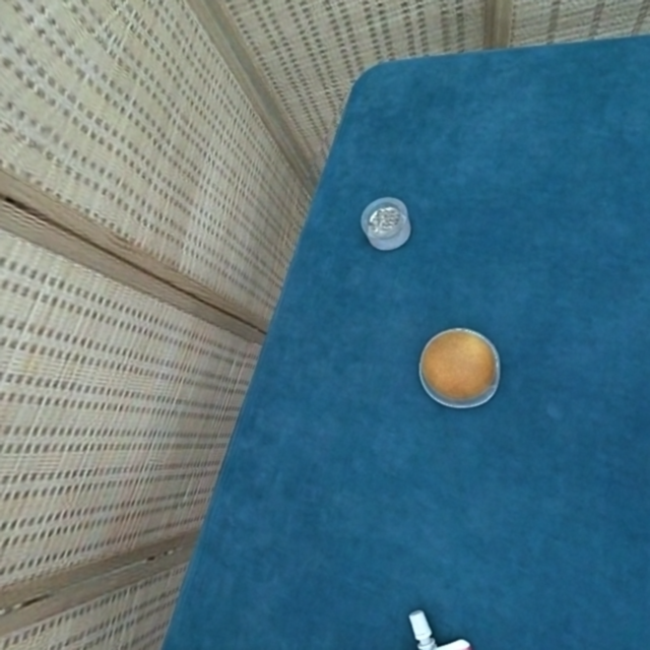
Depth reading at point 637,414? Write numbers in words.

three hundred fifty-seven millimetres

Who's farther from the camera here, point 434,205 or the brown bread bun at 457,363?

point 434,205

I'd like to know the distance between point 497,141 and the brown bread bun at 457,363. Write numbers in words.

three hundred eighteen millimetres

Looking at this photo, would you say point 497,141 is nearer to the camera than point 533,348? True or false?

false

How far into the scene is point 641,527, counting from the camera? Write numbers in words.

three hundred thirty-two millimetres

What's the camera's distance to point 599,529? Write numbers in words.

three hundred forty-two millimetres

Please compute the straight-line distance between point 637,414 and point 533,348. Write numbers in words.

one hundred six millimetres

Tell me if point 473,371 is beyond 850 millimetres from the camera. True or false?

false

